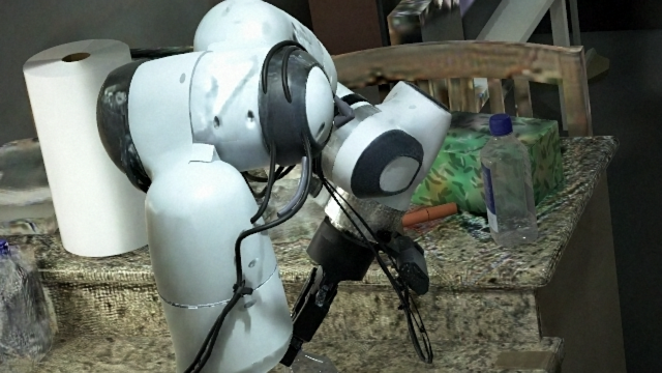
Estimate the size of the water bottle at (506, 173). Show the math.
Real span ~ 15.6 cm
Edges: (502, 135), (515, 245)
Span in the image = sqrt((515 - 502)**2 + (245 - 135)**2) = 111 px
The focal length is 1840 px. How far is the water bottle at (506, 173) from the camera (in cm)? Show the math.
Depth = focal length * real span / span in the image = 1840 * 15.6 / 111 = 258.6 cm
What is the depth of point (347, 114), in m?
1.722
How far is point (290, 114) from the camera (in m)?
1.596
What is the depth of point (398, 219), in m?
2.111
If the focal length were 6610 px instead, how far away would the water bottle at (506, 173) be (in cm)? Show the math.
Depth = focal length * real span / span in the image = 6610 * 15.6 / 111 = 929.0 cm
